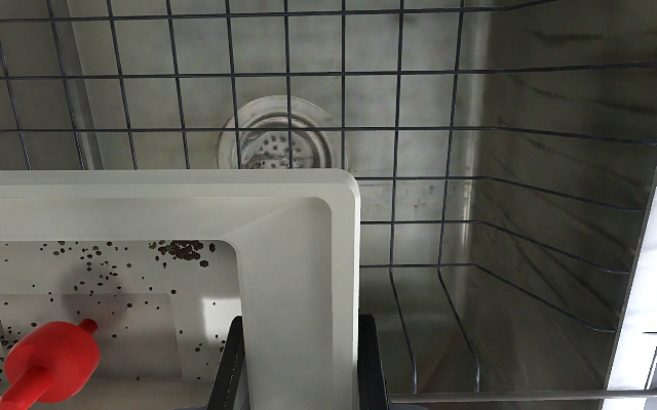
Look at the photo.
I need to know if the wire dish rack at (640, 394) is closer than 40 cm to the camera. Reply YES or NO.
YES

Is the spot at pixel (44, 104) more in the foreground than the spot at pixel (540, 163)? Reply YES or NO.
NO

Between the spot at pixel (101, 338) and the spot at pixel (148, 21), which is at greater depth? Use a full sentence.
Comparing the spot at pixel (101, 338) with the spot at pixel (148, 21), the object at greater depth is the spot at pixel (148, 21).

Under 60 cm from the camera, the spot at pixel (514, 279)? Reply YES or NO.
YES

